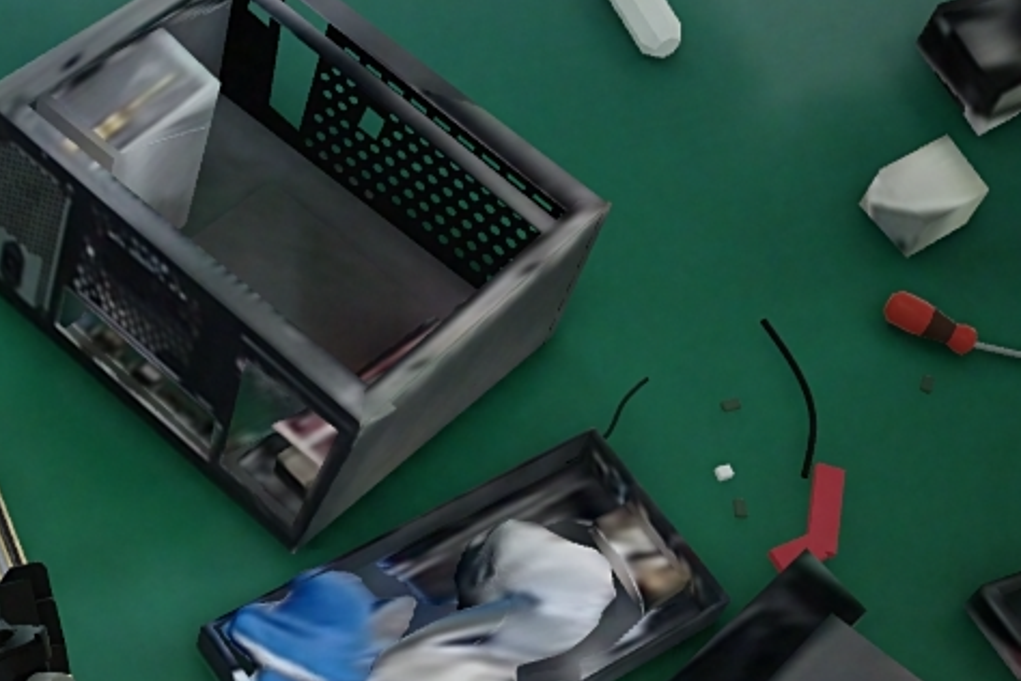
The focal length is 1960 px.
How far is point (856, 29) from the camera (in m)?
1.773
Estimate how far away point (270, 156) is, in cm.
157.7
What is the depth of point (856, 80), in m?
1.740
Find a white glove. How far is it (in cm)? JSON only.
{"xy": [552, 608], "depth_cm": 137.6}
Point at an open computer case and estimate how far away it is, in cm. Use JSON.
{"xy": [169, 287], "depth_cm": 132.9}
